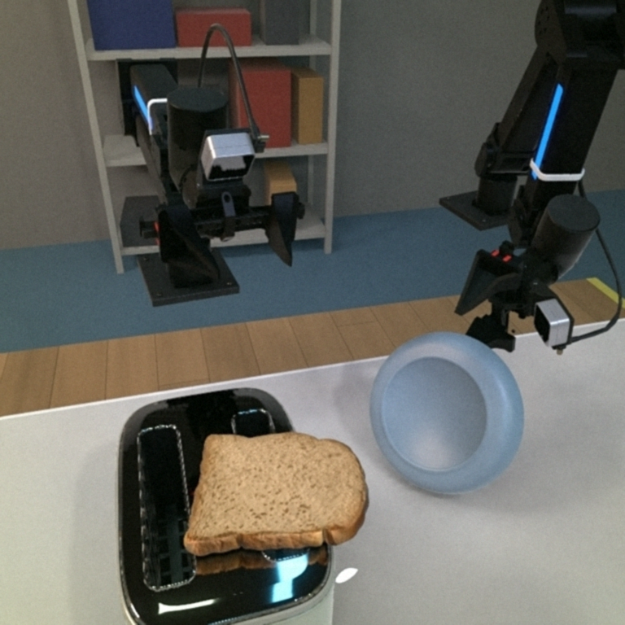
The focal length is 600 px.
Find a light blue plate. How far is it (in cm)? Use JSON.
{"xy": [434, 420], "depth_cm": 75.3}
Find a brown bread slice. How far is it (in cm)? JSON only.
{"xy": [227, 506], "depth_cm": 50.7}
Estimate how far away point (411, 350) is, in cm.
77.9
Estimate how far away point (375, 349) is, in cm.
231.2
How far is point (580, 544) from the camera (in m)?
0.721
